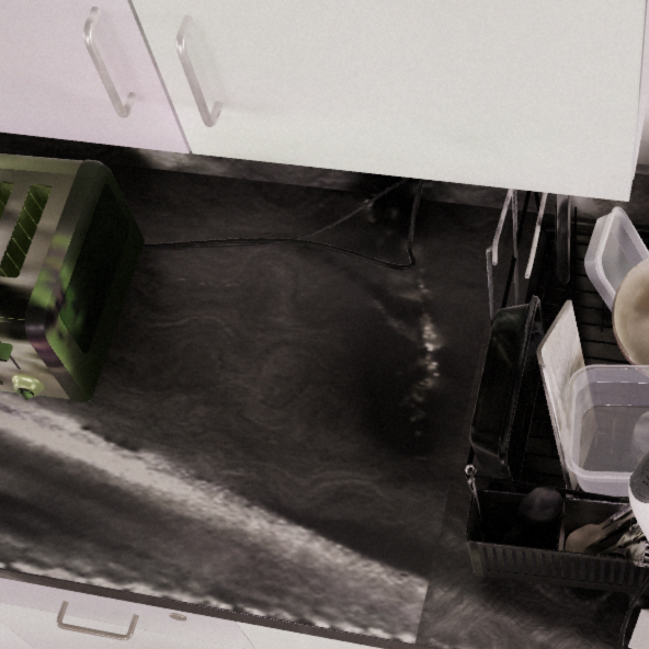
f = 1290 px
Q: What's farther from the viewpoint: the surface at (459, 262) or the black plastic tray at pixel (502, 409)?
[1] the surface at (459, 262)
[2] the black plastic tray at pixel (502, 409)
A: 1
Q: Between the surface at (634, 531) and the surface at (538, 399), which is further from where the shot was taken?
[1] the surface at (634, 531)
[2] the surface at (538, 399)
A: 2
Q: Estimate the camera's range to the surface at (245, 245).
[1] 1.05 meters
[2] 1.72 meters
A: 2
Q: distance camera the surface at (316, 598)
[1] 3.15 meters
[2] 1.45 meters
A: 2
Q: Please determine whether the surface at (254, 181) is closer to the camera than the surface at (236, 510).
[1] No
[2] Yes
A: 1
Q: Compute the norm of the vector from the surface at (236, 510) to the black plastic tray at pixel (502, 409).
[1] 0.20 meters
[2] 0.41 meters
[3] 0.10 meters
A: 2
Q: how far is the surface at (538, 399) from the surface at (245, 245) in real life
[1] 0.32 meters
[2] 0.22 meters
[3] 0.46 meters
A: 3
